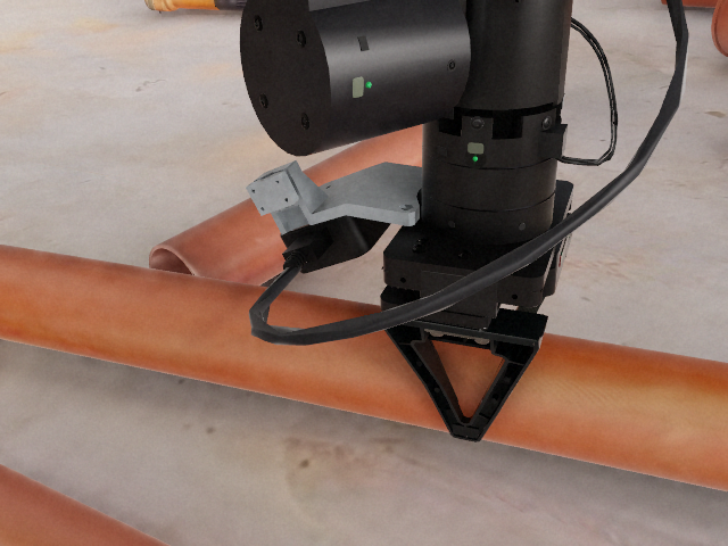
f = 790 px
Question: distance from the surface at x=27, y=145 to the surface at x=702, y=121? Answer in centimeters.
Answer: approximately 67.8 centimetres

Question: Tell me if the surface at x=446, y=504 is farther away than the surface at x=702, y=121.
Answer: nope

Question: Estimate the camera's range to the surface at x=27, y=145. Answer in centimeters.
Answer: approximately 80.9 centimetres

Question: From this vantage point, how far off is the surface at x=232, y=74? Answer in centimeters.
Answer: approximately 96.8 centimetres

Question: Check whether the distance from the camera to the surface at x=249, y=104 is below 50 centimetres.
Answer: nope

